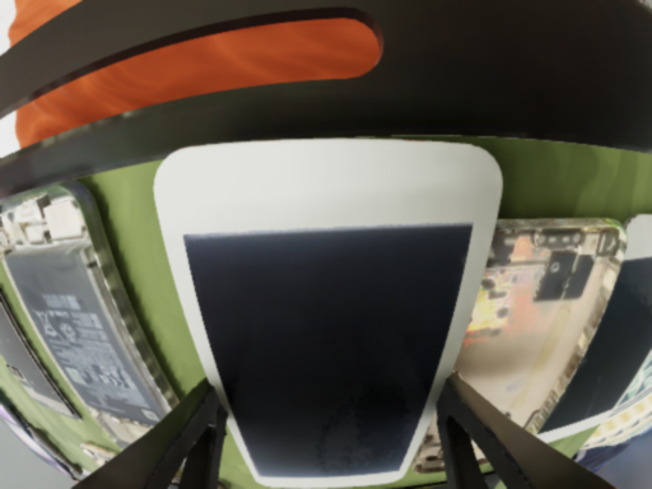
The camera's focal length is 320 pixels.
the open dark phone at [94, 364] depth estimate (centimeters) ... 10.5
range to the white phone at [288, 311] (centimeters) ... 7.2
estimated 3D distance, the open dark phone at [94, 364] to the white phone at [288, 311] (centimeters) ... 10.4
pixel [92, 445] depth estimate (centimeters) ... 16.8
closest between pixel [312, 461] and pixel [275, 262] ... pixel [275, 262]
